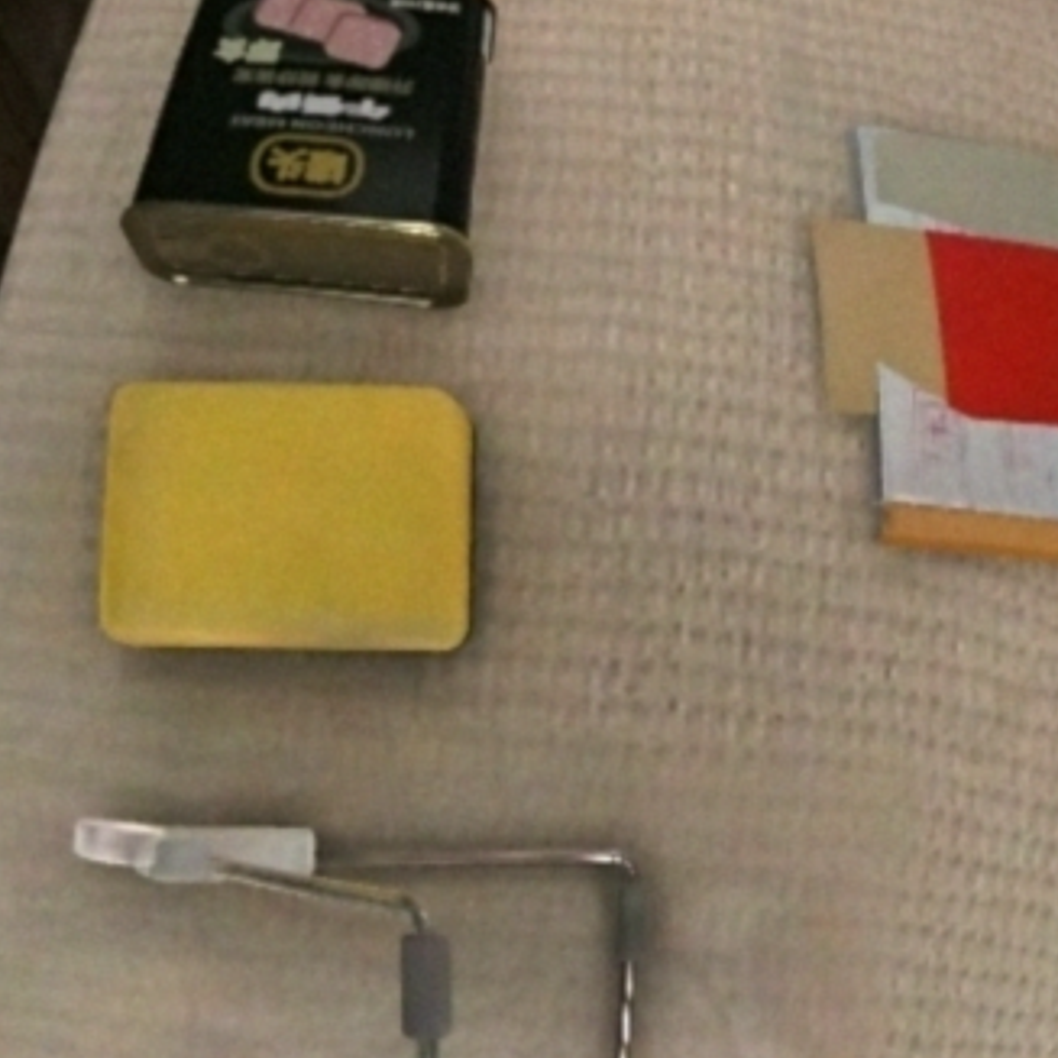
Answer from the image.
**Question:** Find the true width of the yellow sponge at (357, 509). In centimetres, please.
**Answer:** Maybe 9.7 centimetres.

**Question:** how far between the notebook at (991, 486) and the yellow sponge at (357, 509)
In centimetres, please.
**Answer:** Just about 19.1 centimetres.

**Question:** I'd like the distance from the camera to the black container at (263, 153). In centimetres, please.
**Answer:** Its depth is about 26.5 centimetres.

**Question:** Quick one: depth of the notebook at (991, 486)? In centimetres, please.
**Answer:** Its depth is about 29.6 centimetres.

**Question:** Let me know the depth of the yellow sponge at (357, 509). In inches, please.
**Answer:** Approximately 10.6 inches.

